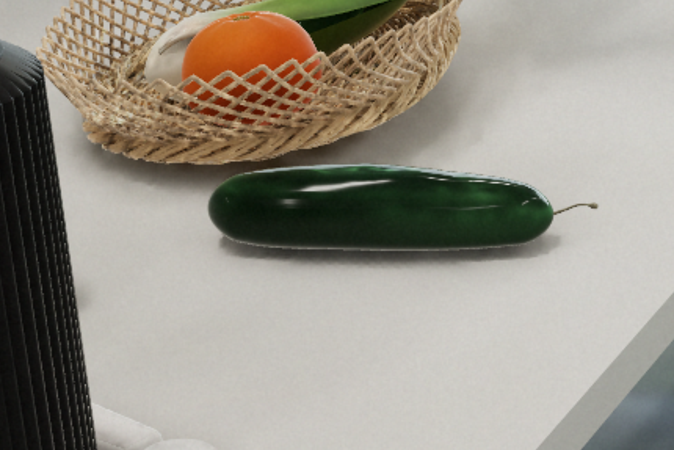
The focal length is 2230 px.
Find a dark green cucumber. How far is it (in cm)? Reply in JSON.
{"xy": [380, 212], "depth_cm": 108.6}
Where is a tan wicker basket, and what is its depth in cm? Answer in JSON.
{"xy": [151, 132], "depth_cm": 119.2}
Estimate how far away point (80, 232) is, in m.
1.154
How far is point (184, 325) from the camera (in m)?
1.049
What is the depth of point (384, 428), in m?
0.948
